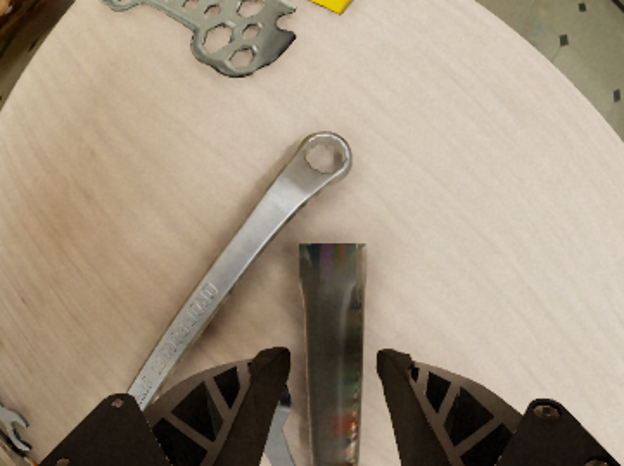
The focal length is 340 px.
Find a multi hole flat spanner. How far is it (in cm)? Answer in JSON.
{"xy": [280, 40], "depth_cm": 12.8}
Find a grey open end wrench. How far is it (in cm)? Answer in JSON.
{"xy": [280, 459], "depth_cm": 13.7}
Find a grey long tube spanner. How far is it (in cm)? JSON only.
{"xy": [337, 461], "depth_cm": 12.0}
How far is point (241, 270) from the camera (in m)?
0.121
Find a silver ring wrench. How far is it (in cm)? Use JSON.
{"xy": [292, 188], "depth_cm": 11.8}
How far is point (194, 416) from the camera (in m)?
0.069
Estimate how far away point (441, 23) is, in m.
0.133
